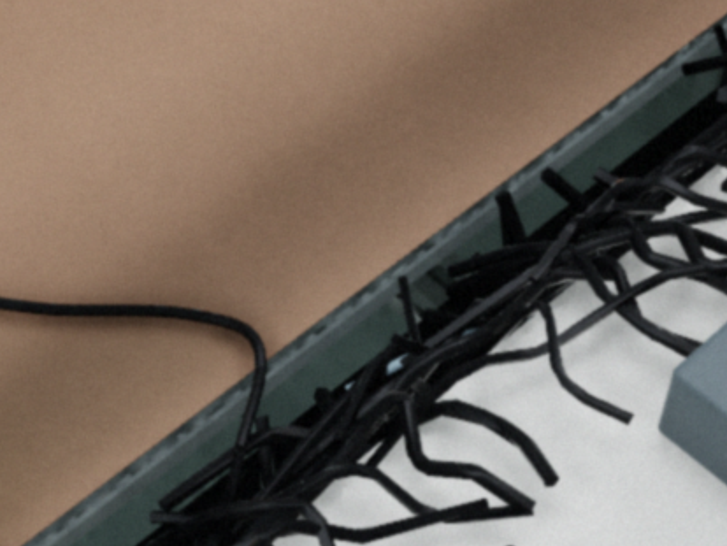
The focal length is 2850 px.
Tell me the distance between the black cable @ (237, 453) and the point at (696, 480).
(A) 99 mm (B) 167 mm
(B) 167 mm
Tell me the distance between the point at (395, 271) and the point at (685, 348).
(A) 260 mm (B) 557 mm (C) 122 mm
(C) 122 mm
Tell me the distance between the point at (641, 236) and the point at (696, 255).
(A) 23 mm (B) 11 mm (C) 48 mm
(A) 23 mm
Tell me the distance between the point at (550, 150) and the point at (485, 199).
(A) 61 mm (B) 38 mm (C) 15 mm (D) 24 mm
(B) 38 mm
What depth does the camera see the point at (696, 480) at?
(A) 2686 mm (B) 1672 mm (C) 648 mm (D) 1040 mm
(D) 1040 mm
